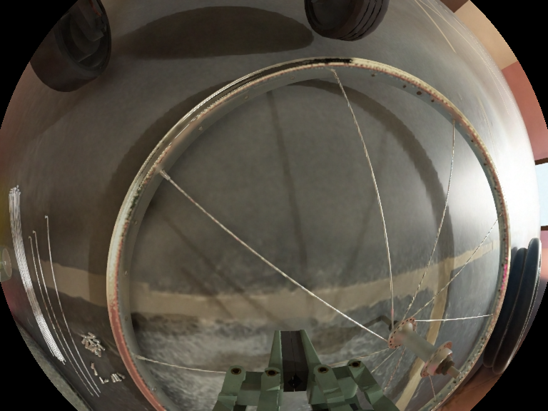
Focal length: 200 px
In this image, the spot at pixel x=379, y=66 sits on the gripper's right.
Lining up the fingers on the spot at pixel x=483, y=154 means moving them 33.3 centimetres right and 19.8 centimetres up.
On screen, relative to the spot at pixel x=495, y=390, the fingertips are higher.
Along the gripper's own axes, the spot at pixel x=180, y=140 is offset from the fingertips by 9.4 centimetres left, 16.9 centimetres up and 0.7 centimetres forward.
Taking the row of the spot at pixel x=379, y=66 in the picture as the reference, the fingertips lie below it.
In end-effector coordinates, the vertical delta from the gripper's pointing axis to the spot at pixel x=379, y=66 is 27.9 centimetres up.
